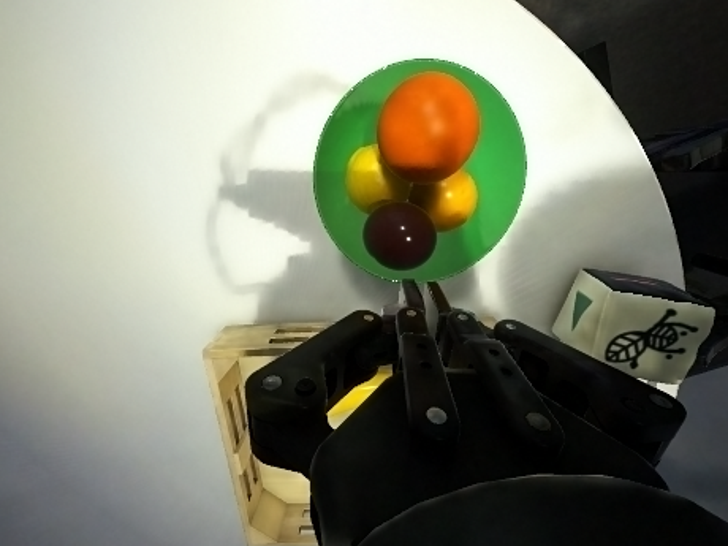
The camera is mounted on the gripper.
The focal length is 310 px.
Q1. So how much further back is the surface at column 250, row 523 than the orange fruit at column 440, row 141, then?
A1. 19 cm

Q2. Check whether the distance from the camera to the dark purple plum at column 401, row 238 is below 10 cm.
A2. no

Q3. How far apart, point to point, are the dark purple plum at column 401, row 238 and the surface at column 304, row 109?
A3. 16 cm

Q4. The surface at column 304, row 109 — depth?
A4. 28 cm

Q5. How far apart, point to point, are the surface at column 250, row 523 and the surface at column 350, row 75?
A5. 51 cm

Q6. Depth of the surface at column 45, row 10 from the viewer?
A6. 26 cm

